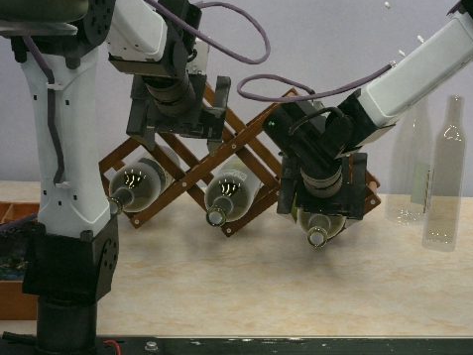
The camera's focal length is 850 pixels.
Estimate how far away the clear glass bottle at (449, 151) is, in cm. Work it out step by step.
True size ~ 25.9 cm
Edge pixels: (438, 250), (456, 95)
Size in pixels = sqrt((456 - 438)**2 + (250 - 95)**2) = 156 px
Distance = focal length * true size / size in pixels = 850 * 25.9 / 156 = 141.1 cm
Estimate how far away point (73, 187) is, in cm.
84.7
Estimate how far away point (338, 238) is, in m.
1.44
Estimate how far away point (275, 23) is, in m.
1.65
